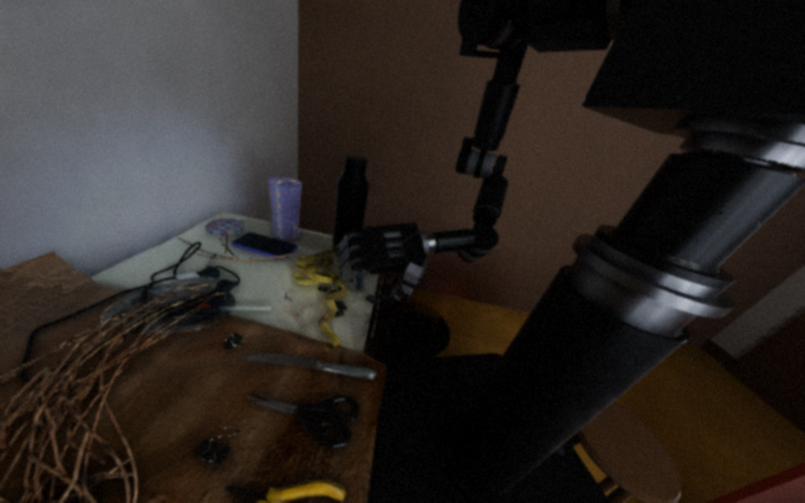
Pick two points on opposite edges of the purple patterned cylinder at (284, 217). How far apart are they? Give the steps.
Physical size: about 18.8 cm
Edge pixels: (284, 177), (284, 240)
Size in the image = 240 - 177 = 63 px
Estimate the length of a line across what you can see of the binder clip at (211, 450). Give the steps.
Physical size: about 3.8 cm
Edge pixels: (198, 446), (227, 457)
Size in the image = sqrt((227 - 198)^2 + (457 - 446)^2) = 31 px
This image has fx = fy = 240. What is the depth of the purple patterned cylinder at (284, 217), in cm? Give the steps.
Depth = focal length * physical size / size in the image = 240 * 18.8 / 63 = 71.6 cm
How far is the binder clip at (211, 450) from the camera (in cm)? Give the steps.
Depth = focal length * physical size / size in the image = 240 * 3.8 / 31 = 29.4 cm
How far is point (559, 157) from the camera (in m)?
1.315
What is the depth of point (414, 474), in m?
0.544
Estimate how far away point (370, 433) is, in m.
0.351
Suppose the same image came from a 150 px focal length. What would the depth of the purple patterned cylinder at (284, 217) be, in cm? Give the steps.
Depth = focal length * physical size / size in the image = 150 * 18.8 / 63 = 44.8 cm
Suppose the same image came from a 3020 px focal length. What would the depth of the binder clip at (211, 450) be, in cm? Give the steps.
Depth = focal length * physical size / size in the image = 3020 * 3.8 / 31 = 370.2 cm
